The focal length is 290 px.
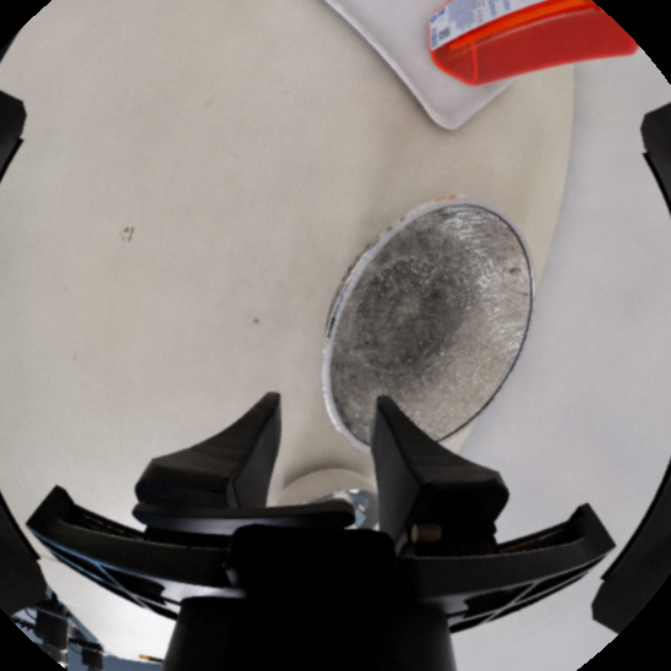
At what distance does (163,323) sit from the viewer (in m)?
0.199

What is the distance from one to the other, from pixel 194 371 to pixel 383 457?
0.183m

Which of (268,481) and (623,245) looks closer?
(268,481)

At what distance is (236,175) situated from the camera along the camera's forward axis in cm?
18.2

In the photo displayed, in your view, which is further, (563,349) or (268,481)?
(563,349)

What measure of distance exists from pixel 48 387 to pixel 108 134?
22.1cm

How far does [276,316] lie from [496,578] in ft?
0.725

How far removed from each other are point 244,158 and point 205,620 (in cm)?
23.5

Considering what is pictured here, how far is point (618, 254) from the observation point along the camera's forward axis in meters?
0.244

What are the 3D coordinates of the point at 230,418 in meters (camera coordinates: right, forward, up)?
(-0.095, 0.249, -0.076)

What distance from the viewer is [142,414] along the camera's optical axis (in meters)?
0.216

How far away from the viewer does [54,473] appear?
0.629 feet

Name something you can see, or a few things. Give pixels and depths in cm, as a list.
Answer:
- orange soap bottle (468, 45): 14.2 cm
- silver mesh strainer bowl (425, 211): 15.7 cm
- white tray (398, 18): 16.0 cm

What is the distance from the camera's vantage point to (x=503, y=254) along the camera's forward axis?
0.752 ft

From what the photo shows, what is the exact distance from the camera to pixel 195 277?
19.8cm

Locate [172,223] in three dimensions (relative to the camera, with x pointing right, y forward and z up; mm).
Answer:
(-117, 177, 80)

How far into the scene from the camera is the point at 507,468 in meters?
0.336

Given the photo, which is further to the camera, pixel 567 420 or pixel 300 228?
pixel 567 420
